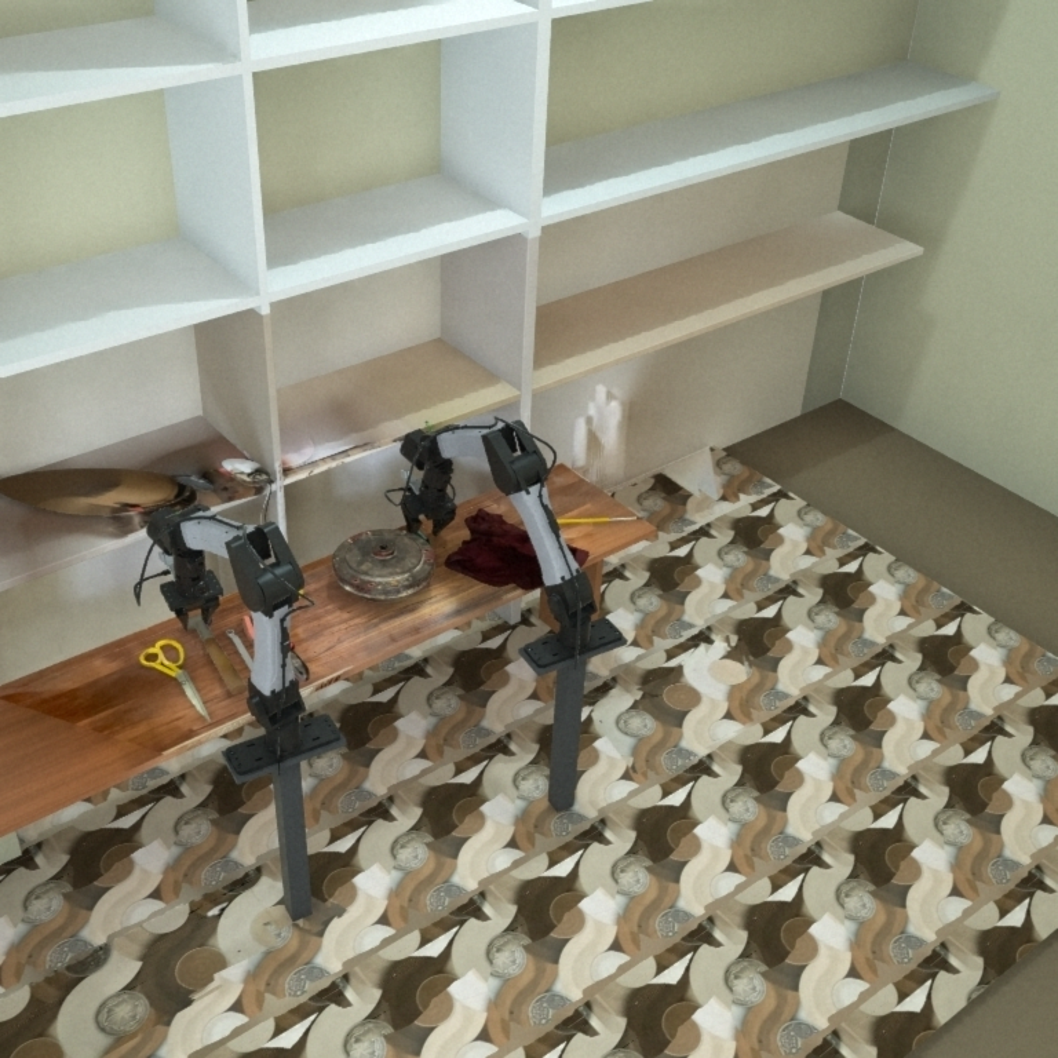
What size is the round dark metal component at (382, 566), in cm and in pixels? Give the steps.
True span ≈ 21.1 cm
Edges: (332, 566), (434, 566)
Apparent span = 434 − 332 = 102 px
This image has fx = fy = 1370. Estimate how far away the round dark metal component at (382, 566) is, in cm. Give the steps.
Distance from the camera = focal length × true span / apparent span = 1370 × 21.1 / 102 = 283.4 cm
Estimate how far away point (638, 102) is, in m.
3.371
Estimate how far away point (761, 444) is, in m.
4.346
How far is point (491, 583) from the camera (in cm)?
290.1
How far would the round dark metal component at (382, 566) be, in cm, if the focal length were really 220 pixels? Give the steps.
Distance from the camera = focal length × true span / apparent span = 220 × 21.1 / 102 = 45.5 cm
